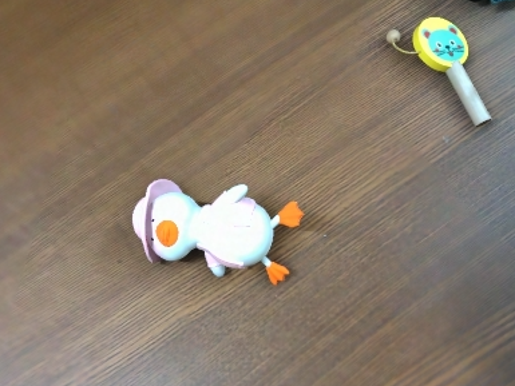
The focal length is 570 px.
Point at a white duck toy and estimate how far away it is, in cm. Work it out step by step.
Location: (237, 238)
Endpoints: (133, 210), (272, 238)
Size in the image = √((272 − 133)² + (238 − 210)²) = 142 px
True size ≈ 10.6 cm
Distance from the camera = focal length × true size / size in the image = 570 × 10.6 / 142 = 42.5 cm
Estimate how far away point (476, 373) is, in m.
0.420
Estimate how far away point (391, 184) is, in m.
0.464
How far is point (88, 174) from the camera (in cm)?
47.5
